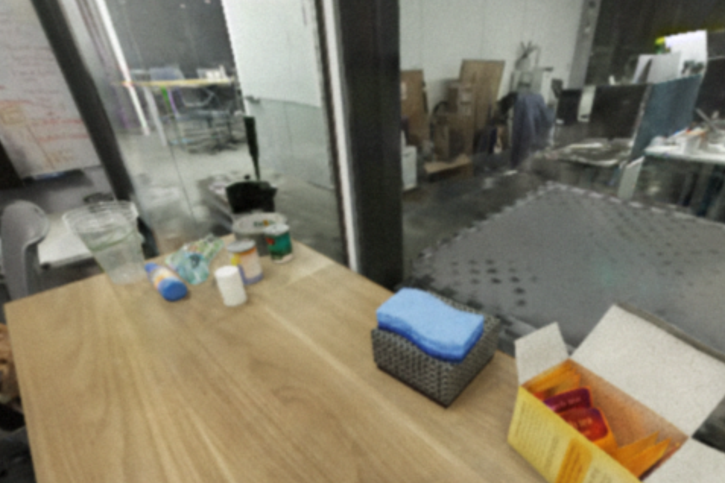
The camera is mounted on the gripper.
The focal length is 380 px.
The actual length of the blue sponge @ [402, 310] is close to 11.1 cm.
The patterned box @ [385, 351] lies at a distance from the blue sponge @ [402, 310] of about 5.3 cm.
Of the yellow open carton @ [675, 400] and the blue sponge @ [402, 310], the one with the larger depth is the blue sponge.
